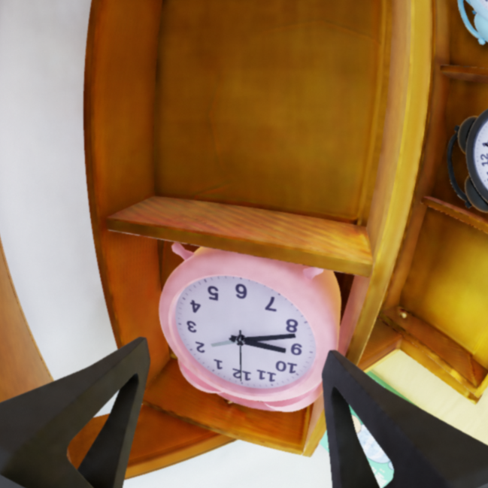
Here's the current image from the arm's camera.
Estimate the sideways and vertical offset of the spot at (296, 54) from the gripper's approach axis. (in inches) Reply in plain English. It's 1.0 inches to the right and 4.7 inches up.
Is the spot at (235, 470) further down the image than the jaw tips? Yes.
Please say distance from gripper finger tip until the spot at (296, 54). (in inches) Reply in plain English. About 5.4 inches straight-line.
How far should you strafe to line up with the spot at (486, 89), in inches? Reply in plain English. Around 8.6 inches to the right.
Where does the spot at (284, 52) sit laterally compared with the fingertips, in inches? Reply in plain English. Roughly 0.8 inches to the right.
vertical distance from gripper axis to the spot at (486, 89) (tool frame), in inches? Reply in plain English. I'd say 6.0 inches up.
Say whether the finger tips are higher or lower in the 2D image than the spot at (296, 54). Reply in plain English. In the 2D image, the finger tips appear lower than the spot at (296, 54).
